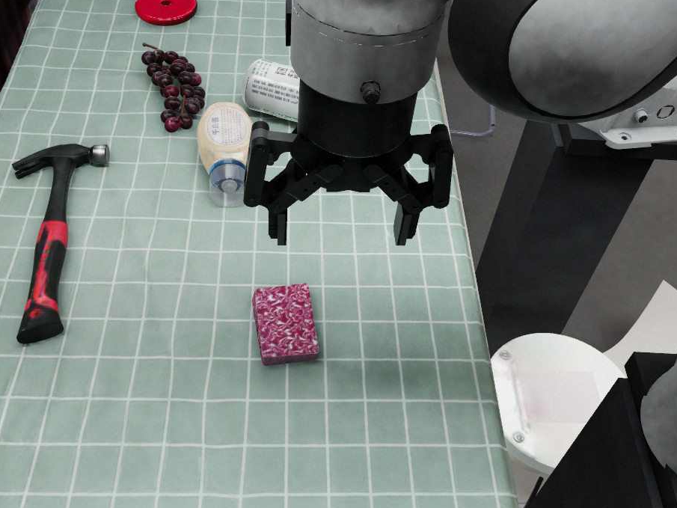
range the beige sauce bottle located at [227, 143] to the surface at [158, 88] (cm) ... 19.6
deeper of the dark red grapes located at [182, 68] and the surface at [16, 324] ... dark red grapes located at [182, 68]
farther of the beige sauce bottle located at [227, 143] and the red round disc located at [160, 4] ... red round disc
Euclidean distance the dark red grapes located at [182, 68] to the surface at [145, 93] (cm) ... 6.4
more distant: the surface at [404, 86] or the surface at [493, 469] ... surface at [493, 469]
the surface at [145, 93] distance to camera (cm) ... 102.0
